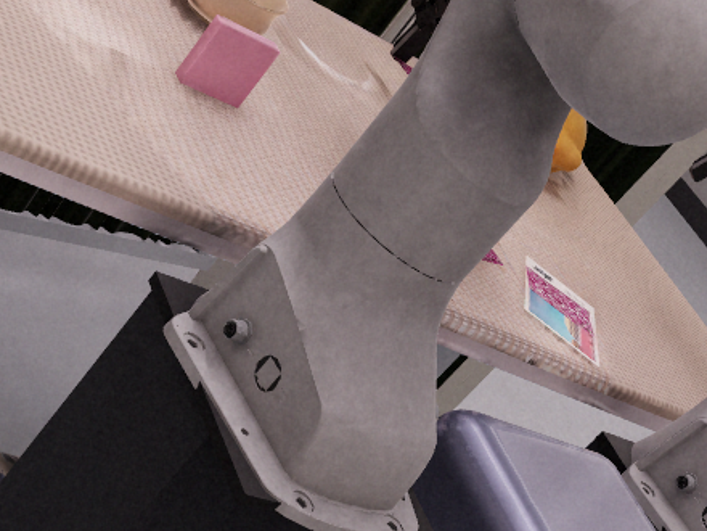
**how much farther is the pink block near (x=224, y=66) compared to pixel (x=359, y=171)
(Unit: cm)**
39 cm

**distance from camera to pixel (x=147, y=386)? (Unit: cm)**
99 cm

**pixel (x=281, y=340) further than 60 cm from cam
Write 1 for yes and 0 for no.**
1

